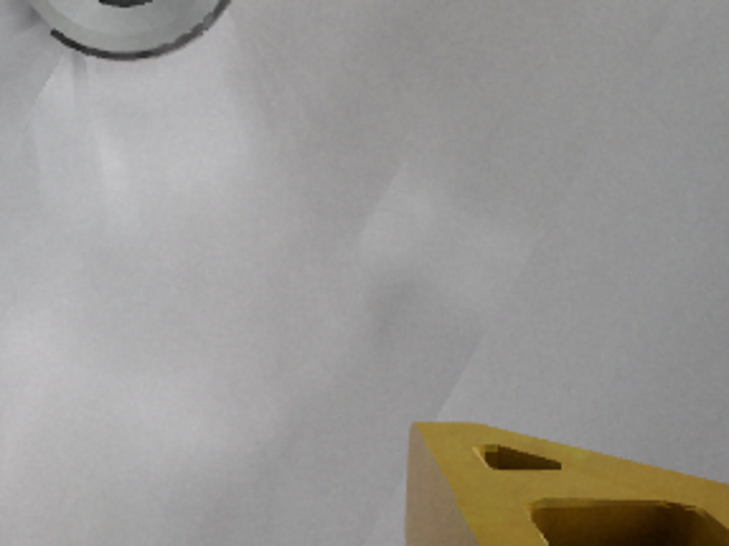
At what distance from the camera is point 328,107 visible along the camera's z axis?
1.013 ft

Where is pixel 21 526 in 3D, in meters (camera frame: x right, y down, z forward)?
(-0.087, 0.064, 0.297)

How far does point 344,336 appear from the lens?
0.990 ft

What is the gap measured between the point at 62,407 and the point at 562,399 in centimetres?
12.9

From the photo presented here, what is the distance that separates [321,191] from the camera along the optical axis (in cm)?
30.8

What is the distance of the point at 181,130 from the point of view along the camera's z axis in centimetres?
30.8

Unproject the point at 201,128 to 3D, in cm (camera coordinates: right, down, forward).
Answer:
(-4.3, -3.8, 30.8)

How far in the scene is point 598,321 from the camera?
0.846 ft

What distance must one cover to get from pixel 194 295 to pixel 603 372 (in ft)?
0.37

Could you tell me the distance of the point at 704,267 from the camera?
0.23 m

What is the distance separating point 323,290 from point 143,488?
0.225ft

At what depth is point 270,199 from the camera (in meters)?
0.31

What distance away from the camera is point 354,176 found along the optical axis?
30.7 centimetres

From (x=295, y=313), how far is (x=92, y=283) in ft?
0.18

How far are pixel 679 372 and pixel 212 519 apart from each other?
0.13 meters

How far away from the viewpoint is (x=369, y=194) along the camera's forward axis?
1.004ft

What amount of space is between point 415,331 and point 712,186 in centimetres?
8.3

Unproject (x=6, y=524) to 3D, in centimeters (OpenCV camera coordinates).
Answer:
(-9.1, 6.4, 29.7)
